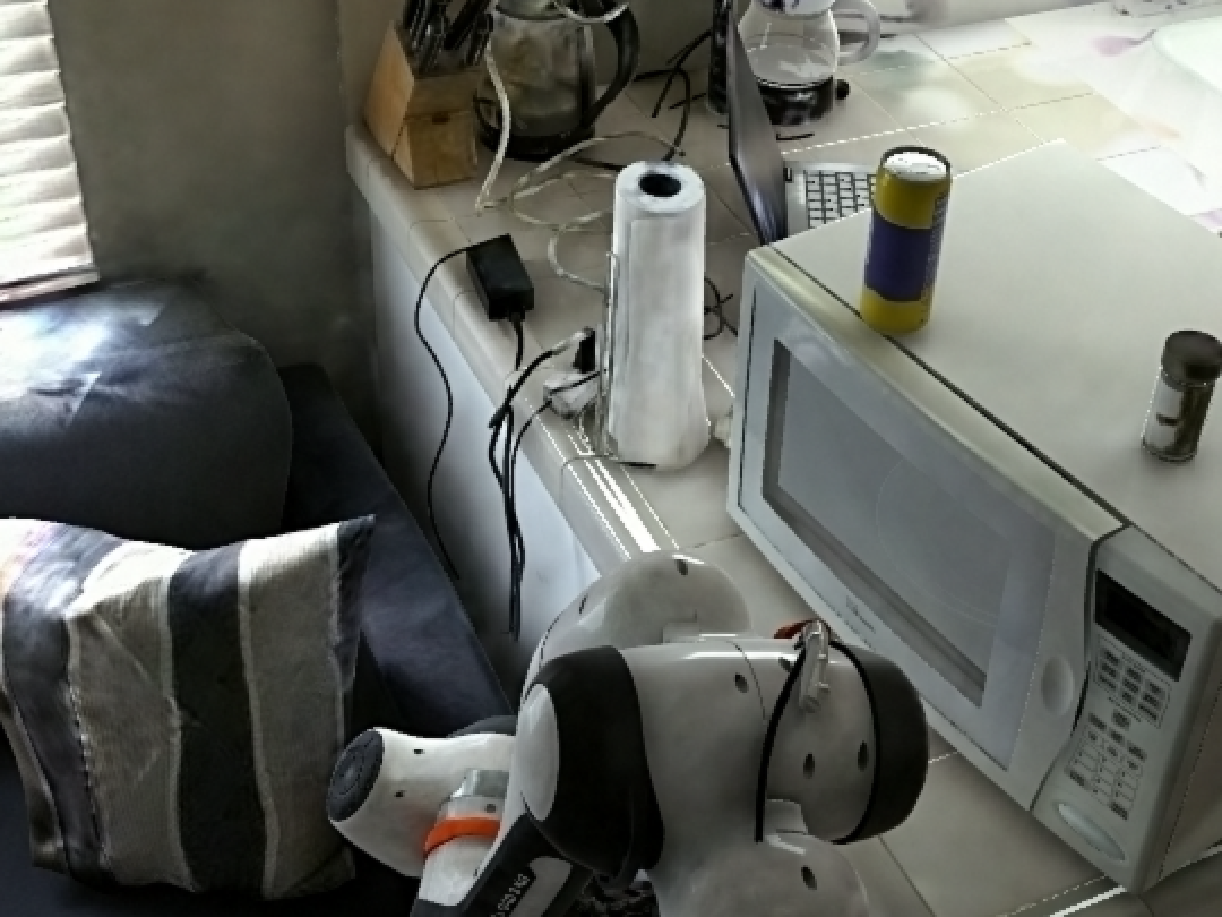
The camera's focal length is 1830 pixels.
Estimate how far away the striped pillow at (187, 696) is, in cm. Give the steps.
True size ≈ 36.4 cm
Edges: (187, 550), (187, 889)
Size in the image = 889 − 550 = 339 px
Distance = focal length × true size ÷ size in the image = 1830 × 36.4 ÷ 339 = 196.5 cm
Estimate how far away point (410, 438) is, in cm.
242.8
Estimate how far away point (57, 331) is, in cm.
212.6
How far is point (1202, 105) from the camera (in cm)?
246.9
